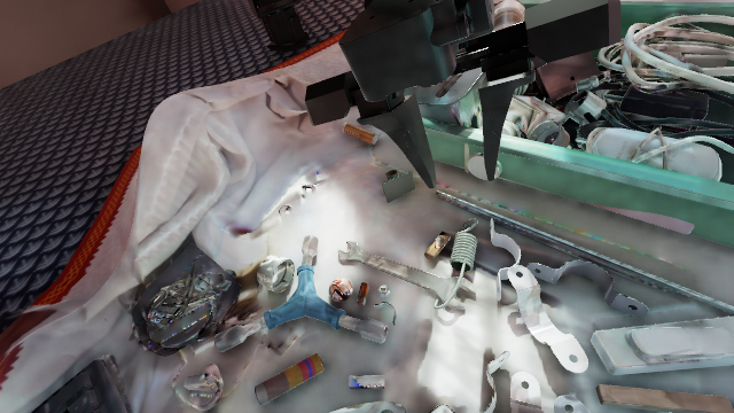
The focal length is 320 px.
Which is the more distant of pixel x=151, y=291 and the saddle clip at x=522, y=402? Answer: Pixel x=151, y=291
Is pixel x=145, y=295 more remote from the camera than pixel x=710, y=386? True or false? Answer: True
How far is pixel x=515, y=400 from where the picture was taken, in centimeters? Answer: 20.6 centimetres
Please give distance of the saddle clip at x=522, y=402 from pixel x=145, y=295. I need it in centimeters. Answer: 32.9 centimetres
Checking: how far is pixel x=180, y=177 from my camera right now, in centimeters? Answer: 34.2 centimetres
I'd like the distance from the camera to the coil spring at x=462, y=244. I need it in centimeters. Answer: 27.7 centimetres
